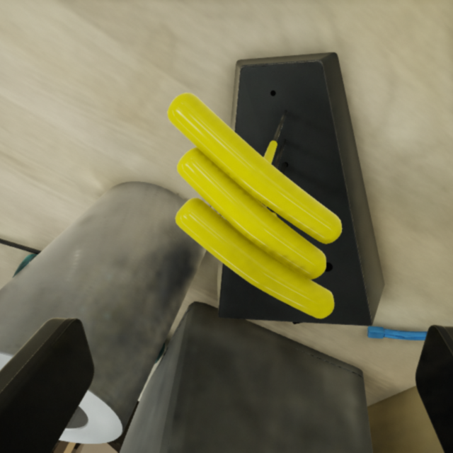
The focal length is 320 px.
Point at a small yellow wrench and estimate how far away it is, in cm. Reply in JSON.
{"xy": [282, 286], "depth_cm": 12.8}
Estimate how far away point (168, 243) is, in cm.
22.7
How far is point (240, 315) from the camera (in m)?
0.271
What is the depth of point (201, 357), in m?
0.293
